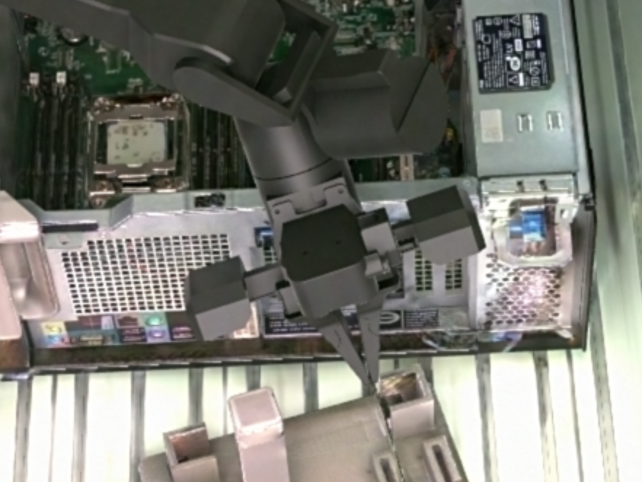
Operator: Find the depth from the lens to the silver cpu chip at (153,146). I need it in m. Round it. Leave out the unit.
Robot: 1.7
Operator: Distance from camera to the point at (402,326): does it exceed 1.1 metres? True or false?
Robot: True.
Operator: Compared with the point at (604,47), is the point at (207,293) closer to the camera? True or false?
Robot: True.
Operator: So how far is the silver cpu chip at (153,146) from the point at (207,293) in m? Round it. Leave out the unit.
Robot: 0.3
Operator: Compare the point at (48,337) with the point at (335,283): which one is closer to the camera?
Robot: point at (335,283)
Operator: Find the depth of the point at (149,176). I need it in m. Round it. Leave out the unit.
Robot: 1.7
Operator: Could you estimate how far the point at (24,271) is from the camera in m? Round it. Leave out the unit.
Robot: 1.6
